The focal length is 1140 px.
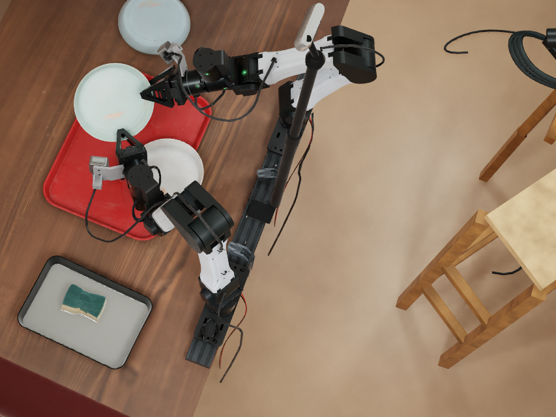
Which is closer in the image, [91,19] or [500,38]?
[91,19]

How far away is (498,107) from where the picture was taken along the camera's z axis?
12.545 feet

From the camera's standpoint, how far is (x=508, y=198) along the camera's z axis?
3.72 meters

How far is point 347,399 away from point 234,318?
1.378 feet

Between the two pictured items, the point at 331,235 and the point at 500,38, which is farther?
the point at 500,38

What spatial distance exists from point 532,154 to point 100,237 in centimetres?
168.6

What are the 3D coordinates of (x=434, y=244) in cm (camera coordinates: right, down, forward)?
(49.7, 11.5, 363.0)

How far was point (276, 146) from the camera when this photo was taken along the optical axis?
109.67 inches

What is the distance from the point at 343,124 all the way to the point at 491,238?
652mm

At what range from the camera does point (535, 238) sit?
2.75m

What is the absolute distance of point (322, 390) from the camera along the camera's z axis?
3.43 m

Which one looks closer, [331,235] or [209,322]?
[209,322]

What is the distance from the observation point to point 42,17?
286.3 centimetres

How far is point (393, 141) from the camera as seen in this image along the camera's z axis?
12.239ft

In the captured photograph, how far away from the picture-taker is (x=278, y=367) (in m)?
3.43

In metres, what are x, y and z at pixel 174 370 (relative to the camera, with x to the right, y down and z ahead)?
(-0.238, 0.372, 2.615)

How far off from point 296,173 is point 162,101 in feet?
3.69

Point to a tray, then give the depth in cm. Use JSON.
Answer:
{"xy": [131, 314], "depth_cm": 263.8}
